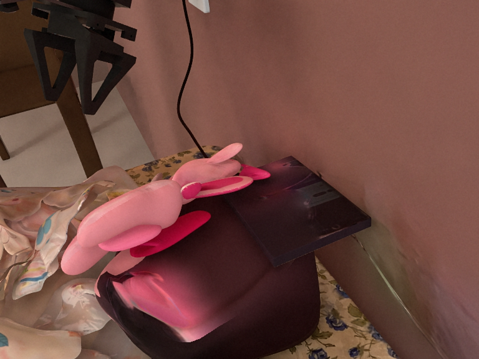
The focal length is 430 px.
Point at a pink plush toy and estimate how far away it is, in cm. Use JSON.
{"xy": [142, 222], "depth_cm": 41.5}
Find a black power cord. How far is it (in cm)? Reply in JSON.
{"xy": [186, 126], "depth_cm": 70.8}
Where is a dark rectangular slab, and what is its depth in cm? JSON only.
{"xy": [292, 192], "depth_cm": 50.0}
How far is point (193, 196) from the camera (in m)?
0.462
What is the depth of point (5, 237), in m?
0.606
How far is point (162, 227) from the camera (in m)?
0.447
